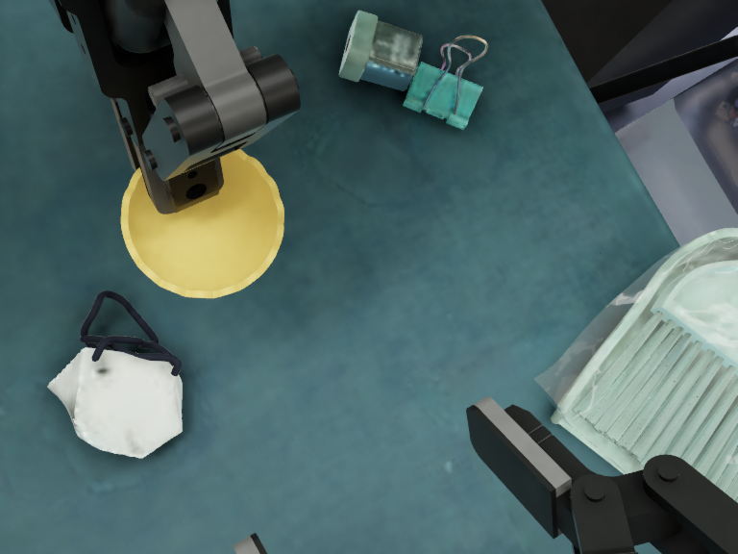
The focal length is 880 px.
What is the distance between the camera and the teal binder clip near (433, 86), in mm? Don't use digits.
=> Four hundred five millimetres
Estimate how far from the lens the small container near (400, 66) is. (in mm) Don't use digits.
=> Three hundred ninety-five millimetres
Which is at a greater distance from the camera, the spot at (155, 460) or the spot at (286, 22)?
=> The spot at (286, 22)
